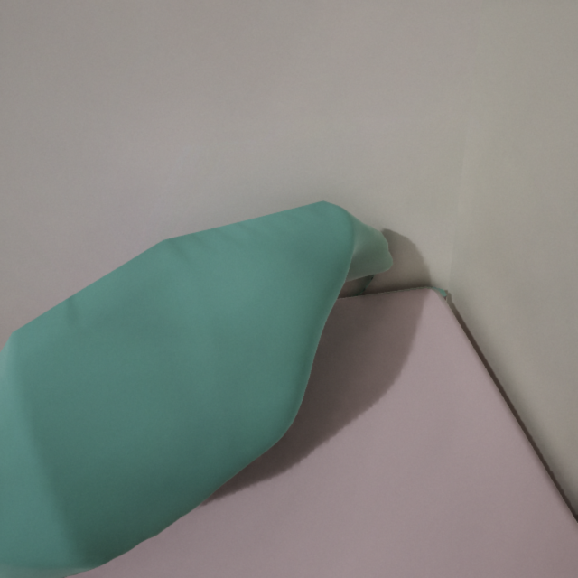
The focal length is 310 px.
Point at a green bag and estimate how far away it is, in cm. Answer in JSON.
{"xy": [97, 440], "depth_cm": 9.8}
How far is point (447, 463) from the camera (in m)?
0.160
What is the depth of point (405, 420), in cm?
18.2
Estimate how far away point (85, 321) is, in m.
0.110
